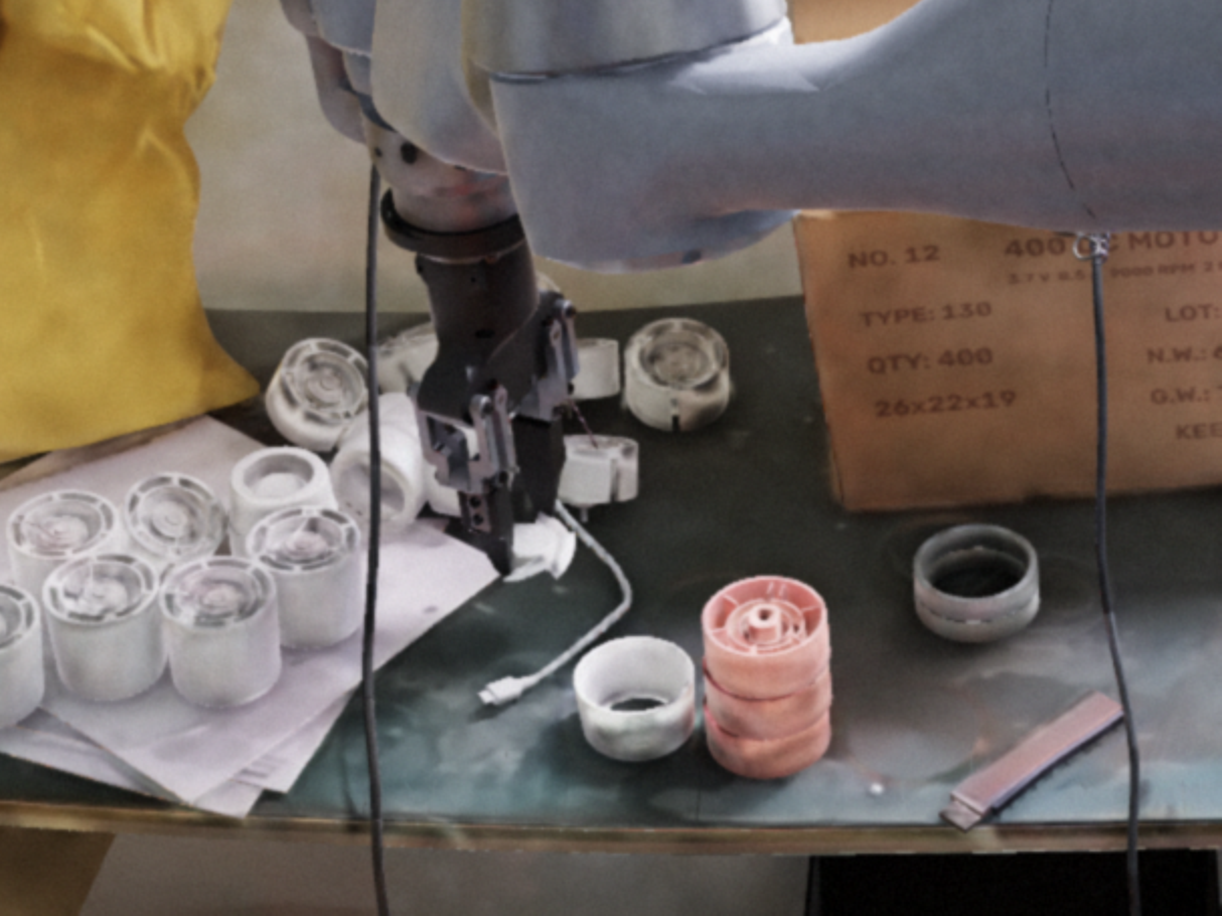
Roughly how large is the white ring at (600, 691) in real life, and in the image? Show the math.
Actual span ≈ 5.2 cm
Edges: (577, 698), (694, 698)
Span in pixels = 694 - 577 = 117 px
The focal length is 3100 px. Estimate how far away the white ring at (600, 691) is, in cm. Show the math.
Depth = focal length * actual span / span in pixels = 3100 * 5.2 / 117 = 137.8 cm
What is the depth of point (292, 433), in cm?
160.0
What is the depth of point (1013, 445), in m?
1.479
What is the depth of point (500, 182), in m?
1.304
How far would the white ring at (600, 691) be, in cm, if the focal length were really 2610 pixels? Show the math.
Depth = focal length * actual span / span in pixels = 2610 * 5.2 / 117 = 116.0 cm
